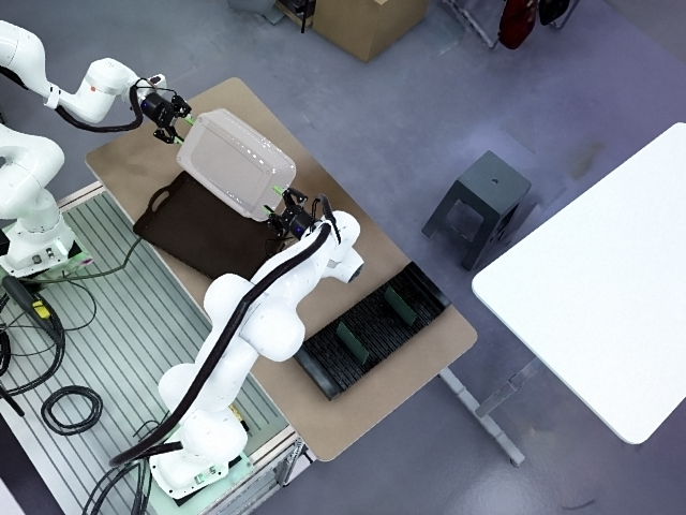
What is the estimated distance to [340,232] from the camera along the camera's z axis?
1.621m

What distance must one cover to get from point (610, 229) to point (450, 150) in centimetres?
143.3

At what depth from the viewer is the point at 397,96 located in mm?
3731

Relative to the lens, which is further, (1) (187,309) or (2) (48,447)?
(1) (187,309)

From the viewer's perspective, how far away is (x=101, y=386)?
190.8cm

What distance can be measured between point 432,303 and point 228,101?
3.233ft

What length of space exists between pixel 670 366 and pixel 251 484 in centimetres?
131.3

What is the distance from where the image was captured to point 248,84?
141.69 inches

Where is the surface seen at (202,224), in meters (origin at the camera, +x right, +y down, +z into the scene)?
(-0.430, -0.100, 2.054)

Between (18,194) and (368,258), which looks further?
(368,258)

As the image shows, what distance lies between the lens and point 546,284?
2138mm

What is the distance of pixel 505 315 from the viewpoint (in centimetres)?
205.9

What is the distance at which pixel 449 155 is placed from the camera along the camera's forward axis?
3584 millimetres

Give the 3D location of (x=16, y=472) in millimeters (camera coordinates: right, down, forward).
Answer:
(-1214, 799, 2501)

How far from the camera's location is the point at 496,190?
2.940 metres

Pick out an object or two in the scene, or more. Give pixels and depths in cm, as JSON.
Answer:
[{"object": "green pcb", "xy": [348, 337], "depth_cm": 187.7}, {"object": "black pcb rack", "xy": [319, 349], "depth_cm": 189.6}, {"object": "stool", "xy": [496, 201], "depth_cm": 291.2}, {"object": "clear plastic box", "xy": [211, 147], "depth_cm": 191.3}]

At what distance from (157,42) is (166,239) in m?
2.029

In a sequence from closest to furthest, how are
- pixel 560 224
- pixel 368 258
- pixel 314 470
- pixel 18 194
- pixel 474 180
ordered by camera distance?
1. pixel 18 194
2. pixel 368 258
3. pixel 560 224
4. pixel 314 470
5. pixel 474 180
